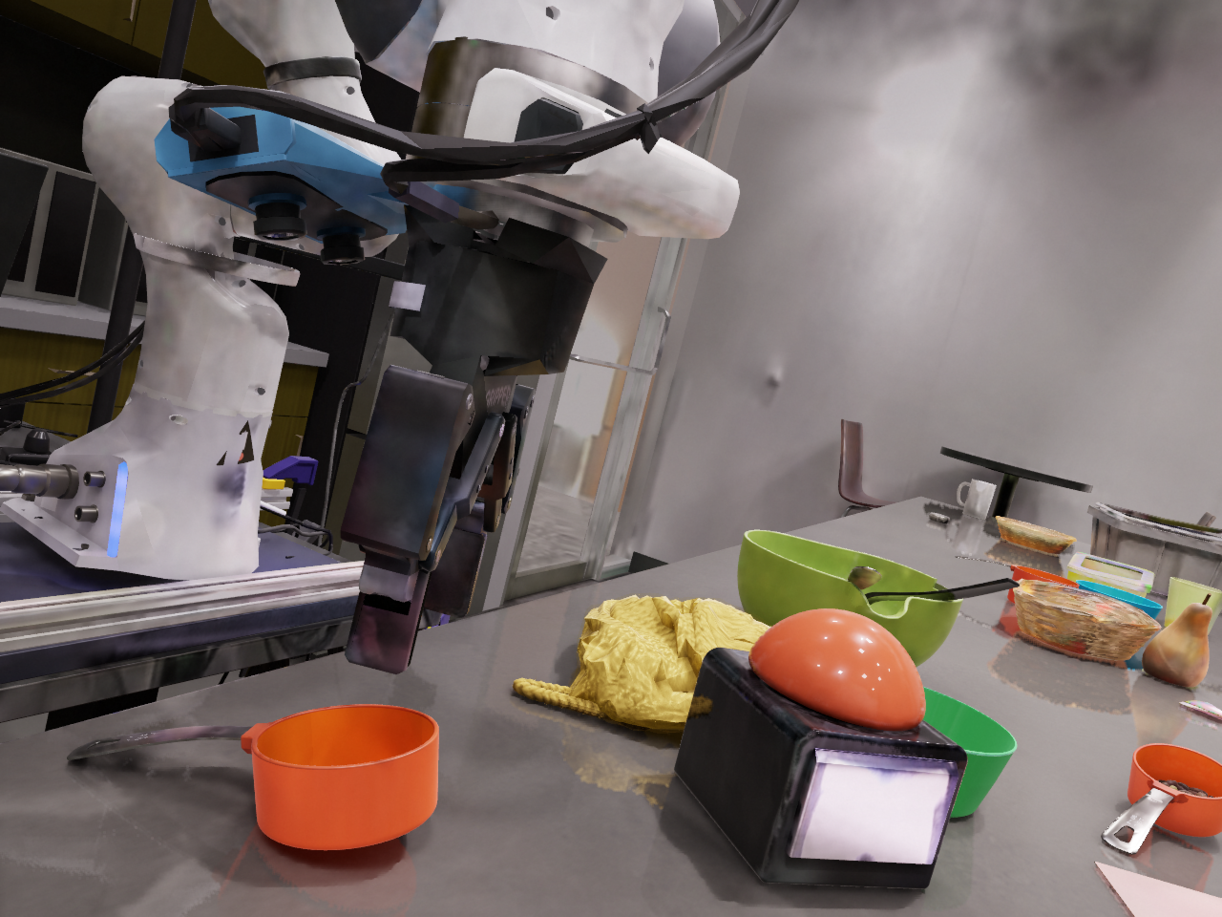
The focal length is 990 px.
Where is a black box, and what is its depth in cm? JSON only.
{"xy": [811, 729], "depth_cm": 44.5}
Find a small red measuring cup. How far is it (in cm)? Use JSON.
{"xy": [1191, 821], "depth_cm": 64.0}
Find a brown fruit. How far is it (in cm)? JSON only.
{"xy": [1170, 657], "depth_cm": 113.1}
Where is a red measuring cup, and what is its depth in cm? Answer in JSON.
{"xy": [367, 791], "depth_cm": 37.1}
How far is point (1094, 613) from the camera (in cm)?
131.9
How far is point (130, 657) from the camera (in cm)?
72.7
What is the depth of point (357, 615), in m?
0.339
